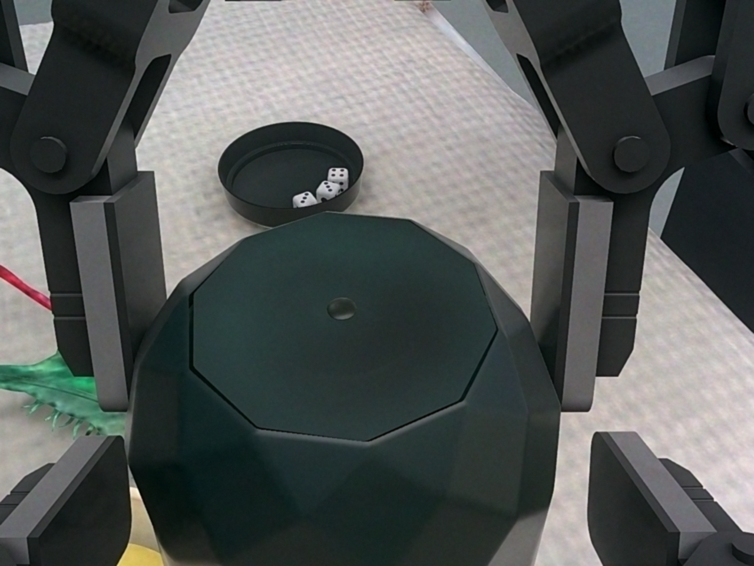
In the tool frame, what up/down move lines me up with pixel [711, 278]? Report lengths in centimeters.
Move the gripper 5 cm down.

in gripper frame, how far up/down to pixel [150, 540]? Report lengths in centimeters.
The gripper's vertical error to pixel [150, 540], expressed in its own frame, is 7 cm down.

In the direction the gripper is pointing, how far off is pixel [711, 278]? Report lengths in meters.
I'd say 0.37 m.

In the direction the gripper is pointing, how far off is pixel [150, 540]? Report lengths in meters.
I'd say 0.08 m.

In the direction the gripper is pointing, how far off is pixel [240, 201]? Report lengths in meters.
I'd say 0.28 m.

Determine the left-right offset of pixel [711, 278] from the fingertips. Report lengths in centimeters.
23 cm to the right.

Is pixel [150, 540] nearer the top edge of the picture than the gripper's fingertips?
No.

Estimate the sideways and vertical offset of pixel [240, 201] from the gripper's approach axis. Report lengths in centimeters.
Move 7 cm to the left and 2 cm up.

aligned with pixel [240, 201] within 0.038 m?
no

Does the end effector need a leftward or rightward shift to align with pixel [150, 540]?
My answer: left.

